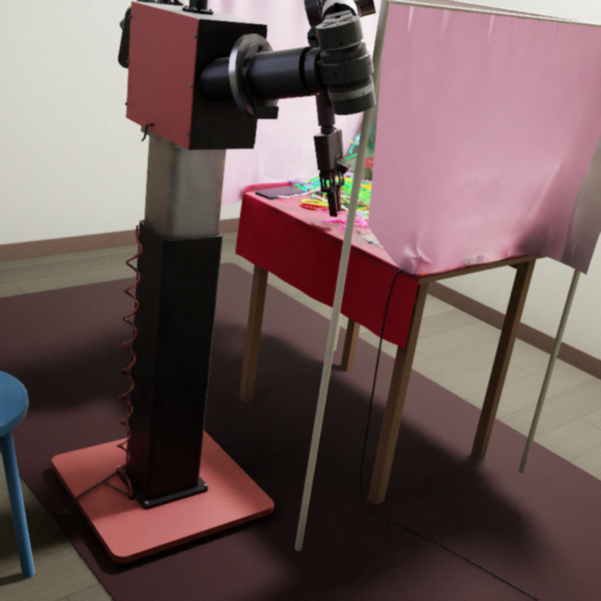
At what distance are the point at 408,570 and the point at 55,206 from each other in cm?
244.4

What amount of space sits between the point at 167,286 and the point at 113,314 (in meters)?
1.44

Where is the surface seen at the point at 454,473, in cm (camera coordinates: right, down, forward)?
(48.4, 54.5, 251.1)

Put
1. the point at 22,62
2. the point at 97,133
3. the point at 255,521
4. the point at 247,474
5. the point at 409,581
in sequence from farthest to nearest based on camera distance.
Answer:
the point at 97,133 > the point at 22,62 > the point at 247,474 > the point at 255,521 > the point at 409,581

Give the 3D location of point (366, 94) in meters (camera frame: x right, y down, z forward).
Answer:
(0.125, -0.389, 1.507)

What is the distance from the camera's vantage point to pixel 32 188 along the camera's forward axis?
3601mm

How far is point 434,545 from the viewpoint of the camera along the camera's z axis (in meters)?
2.18

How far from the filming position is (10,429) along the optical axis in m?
1.69

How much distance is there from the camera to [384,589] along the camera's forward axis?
2.00 metres

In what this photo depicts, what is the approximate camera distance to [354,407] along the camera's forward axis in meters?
2.81

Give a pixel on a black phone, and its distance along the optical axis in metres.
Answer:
(271,192), 2.480 metres

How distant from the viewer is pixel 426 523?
2.26 metres

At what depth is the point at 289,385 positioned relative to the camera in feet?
9.51

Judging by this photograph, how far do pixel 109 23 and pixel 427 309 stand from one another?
193.6 cm

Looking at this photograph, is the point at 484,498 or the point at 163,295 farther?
the point at 484,498

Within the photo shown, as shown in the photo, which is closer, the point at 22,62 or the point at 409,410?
the point at 409,410

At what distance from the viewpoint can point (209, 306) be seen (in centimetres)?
197.6

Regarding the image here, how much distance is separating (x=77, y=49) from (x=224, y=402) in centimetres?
178.5
